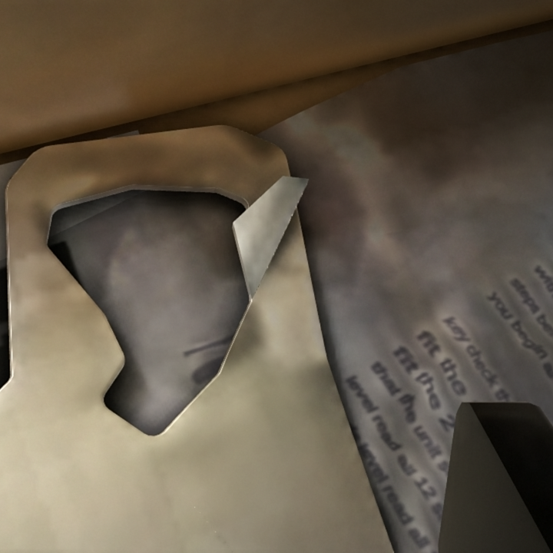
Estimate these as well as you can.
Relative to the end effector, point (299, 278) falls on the right.
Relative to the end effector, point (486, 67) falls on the right.
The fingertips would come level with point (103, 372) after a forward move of 29 millimeters.
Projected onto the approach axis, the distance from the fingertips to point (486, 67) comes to 84 millimeters.
